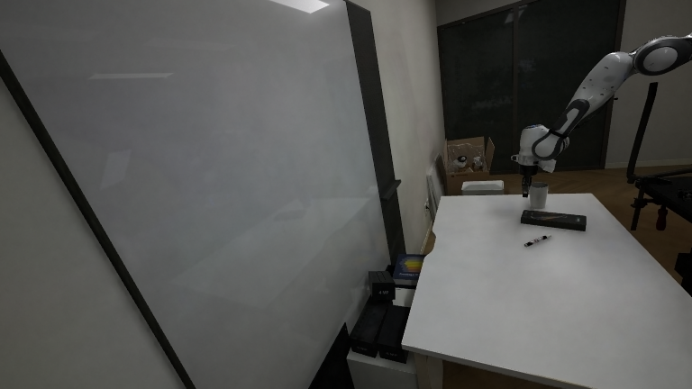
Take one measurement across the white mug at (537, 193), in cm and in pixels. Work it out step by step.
Actual span ≈ 15.0 cm
Edges: (536, 208), (539, 182)
Span in the image = sqrt((539 - 536)^2 + (208 - 182)^2) = 26 px
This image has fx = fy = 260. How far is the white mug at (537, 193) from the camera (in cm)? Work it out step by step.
Depth = focal length * actual span / span in the image = 260 * 15.0 / 26 = 150.0 cm
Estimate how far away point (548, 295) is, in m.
0.90
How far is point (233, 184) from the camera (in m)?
0.65
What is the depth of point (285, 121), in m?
0.82
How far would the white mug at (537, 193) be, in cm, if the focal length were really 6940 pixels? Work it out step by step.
Depth = focal length * actual span / span in the image = 6940 * 15.0 / 26 = 4003.8 cm
